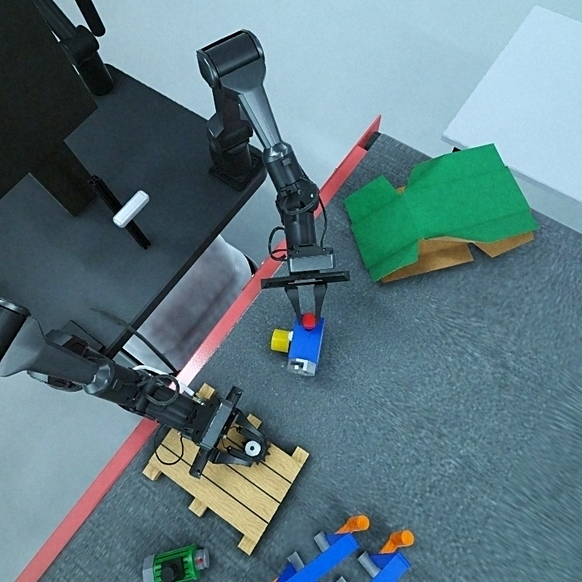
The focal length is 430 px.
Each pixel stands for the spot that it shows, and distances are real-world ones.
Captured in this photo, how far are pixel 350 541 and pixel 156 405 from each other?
37.3 cm

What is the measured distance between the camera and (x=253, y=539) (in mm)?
767

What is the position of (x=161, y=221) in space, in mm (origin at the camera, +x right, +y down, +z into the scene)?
(-321, -172, 1072)

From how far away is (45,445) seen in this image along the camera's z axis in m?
1.630

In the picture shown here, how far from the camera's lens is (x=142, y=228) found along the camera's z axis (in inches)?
42.02

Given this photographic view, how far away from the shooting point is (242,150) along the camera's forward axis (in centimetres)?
101.8

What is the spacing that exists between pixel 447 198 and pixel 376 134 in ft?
0.999

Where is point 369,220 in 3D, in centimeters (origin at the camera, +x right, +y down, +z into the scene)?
(17.8, -16.0, 97.8)

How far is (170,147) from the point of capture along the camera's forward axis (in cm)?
115.2

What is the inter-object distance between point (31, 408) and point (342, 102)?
6.377 ft

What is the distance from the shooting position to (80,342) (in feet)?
2.674

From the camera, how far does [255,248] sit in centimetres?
188.3

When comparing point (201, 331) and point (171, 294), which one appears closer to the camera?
point (171, 294)

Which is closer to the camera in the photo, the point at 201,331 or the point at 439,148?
the point at 201,331

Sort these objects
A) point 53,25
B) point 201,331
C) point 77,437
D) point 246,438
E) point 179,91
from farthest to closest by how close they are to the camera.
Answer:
point 179,91 → point 77,437 → point 201,331 → point 53,25 → point 246,438

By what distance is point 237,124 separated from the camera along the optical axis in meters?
0.945

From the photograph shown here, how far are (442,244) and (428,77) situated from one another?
158.1cm
